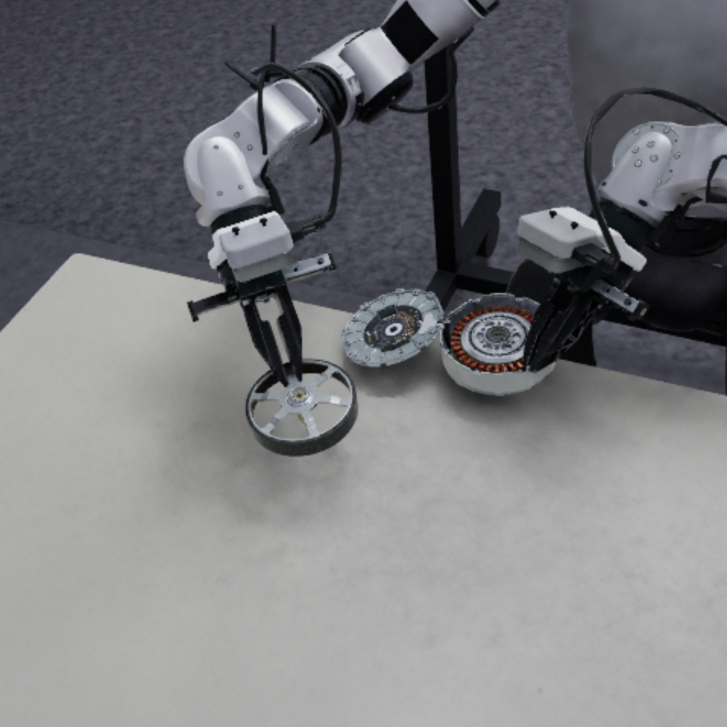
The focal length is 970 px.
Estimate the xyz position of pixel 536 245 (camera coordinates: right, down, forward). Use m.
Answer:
(0.124, -0.085, 0.695)

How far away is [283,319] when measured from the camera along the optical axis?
744 mm

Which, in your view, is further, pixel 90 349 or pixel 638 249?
pixel 90 349

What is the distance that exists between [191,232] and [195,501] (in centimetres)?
162.6

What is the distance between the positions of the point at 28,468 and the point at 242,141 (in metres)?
0.325

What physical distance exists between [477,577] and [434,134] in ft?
3.679

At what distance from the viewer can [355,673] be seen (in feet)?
2.157

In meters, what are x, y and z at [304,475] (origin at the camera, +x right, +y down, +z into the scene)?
(-0.047, 0.088, 0.773)

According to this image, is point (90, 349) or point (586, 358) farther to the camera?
point (586, 358)

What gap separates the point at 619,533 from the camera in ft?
2.335

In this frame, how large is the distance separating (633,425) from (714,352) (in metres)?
1.202

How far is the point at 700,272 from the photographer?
0.958m

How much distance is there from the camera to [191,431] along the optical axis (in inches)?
32.09

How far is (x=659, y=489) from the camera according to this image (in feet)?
2.408

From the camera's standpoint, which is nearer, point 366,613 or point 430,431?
point 366,613

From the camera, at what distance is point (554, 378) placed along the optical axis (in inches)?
32.20

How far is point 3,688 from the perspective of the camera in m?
0.672
